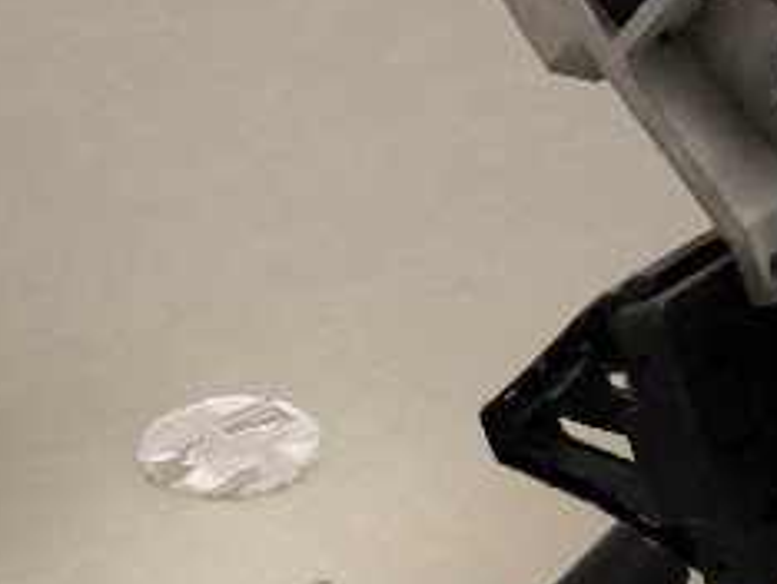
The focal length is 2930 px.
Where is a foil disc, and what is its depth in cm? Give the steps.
Pixel: (283, 446)
Edge pixels: (139, 446), (322, 446)
Size in the image = 322 - 139 = 183 px
Actual size ~ 7.9 cm
Depth = focal length * actual size / size in the image = 2930 * 7.9 / 183 = 126.5 cm
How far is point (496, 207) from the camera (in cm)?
148.3
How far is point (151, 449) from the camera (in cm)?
127.1
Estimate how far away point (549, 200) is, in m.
1.490
